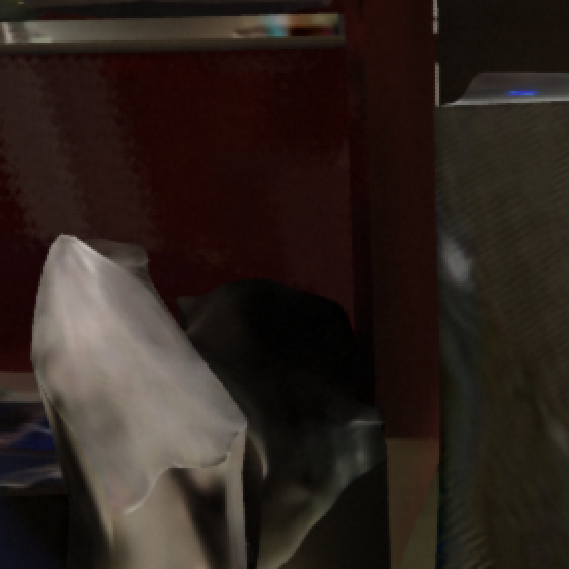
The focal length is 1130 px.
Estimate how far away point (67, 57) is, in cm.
141.0
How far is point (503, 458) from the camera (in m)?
0.826
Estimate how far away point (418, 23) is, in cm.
115.8
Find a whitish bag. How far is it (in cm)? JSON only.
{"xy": [156, 557], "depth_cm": 88.4}
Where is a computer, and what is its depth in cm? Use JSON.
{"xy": [527, 369], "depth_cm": 80.8}
